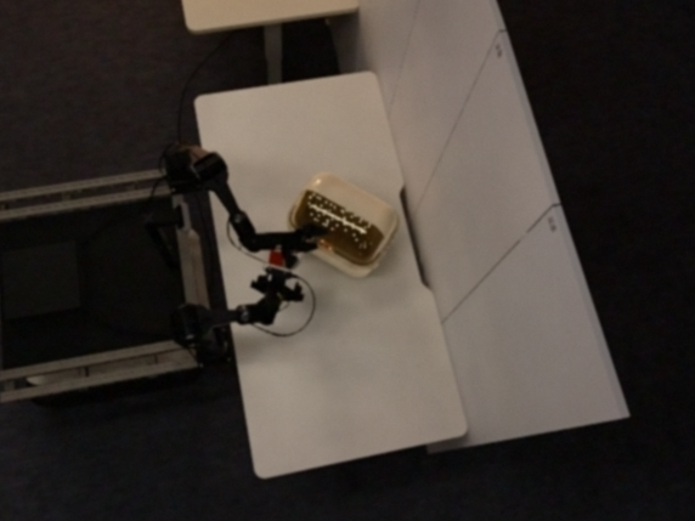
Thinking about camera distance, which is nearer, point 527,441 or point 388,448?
point 388,448

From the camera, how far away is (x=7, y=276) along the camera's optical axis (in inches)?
83.32

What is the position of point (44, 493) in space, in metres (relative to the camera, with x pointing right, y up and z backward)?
(-1.240, -0.954, -2.705)

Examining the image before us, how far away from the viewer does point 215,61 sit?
3.41 meters

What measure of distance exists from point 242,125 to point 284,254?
2.123 feet

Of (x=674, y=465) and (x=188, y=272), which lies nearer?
(x=188, y=272)

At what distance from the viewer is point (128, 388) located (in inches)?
105.45

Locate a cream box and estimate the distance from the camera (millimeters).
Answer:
[334, 203], 2120 millimeters

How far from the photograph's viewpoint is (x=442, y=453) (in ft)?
9.45

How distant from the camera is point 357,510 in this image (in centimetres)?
278.0

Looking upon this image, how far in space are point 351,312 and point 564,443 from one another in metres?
1.30

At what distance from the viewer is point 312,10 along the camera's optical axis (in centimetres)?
265.2

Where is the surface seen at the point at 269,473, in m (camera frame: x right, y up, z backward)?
(-0.246, -0.667, -2.089)

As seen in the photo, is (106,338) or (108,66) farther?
(108,66)

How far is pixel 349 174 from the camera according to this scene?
7.996 feet

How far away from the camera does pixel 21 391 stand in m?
2.05

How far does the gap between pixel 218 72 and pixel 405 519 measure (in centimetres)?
230.9

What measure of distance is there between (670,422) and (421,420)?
1.47 m
